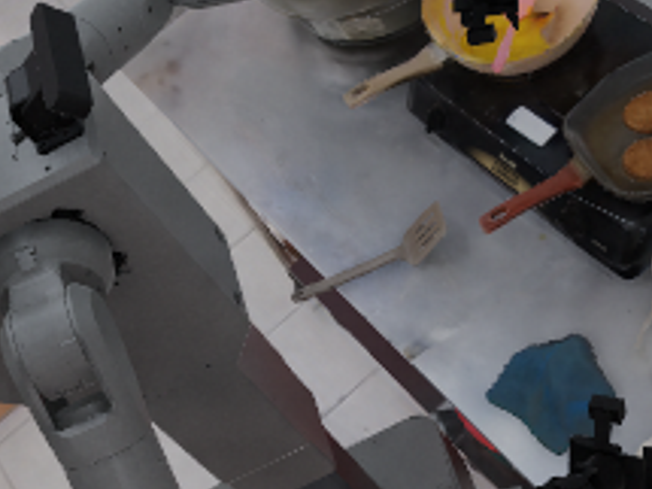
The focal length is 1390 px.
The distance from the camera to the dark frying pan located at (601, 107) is 2.20 m.
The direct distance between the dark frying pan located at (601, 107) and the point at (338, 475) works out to 0.77 m.
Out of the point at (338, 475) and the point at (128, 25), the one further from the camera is the point at (338, 475).
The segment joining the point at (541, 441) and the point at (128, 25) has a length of 0.87 m.
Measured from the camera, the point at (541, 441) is 2.08 m away.
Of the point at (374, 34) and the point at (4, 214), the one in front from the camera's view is the point at (4, 214).
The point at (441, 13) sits 2.39 m from the camera.
